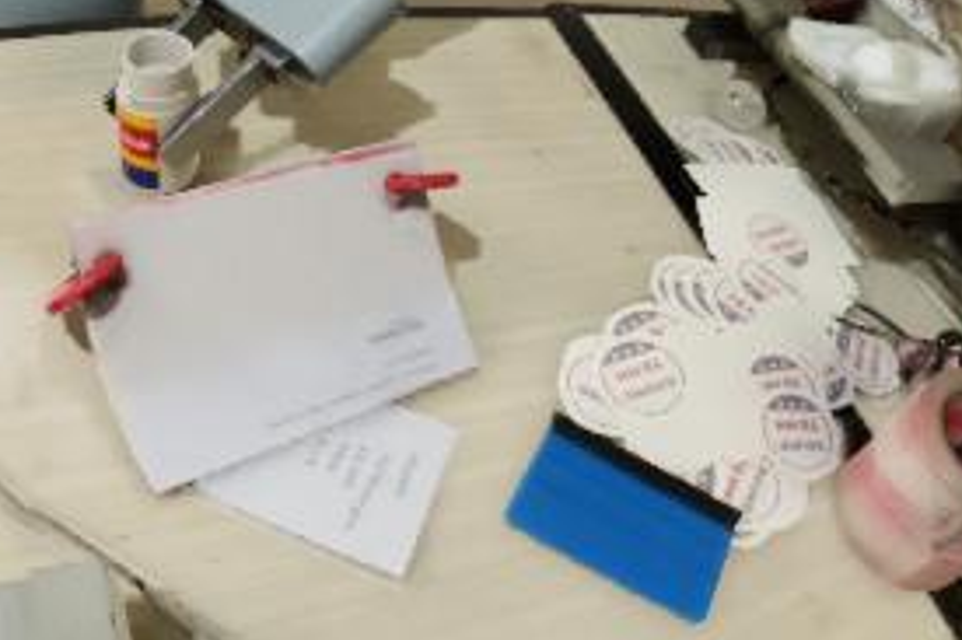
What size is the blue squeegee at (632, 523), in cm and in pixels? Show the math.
Real size ≈ 13.0 cm
Opposite edges: (528, 467), (720, 571)
Size in the image = √((720 − 528)² + (571 − 467)²) = 218 px
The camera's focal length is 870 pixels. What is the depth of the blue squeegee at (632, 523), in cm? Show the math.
Depth = focal length × real size ÷ size in the image = 870 × 13.0 ÷ 218 = 51.9 cm
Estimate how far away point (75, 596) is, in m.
0.290
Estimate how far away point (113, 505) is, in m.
0.396
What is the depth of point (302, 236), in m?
0.478
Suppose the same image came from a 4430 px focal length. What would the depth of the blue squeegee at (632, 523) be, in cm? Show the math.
Depth = focal length × real size ÷ size in the image = 4430 × 13.0 ÷ 218 = 264.2 cm
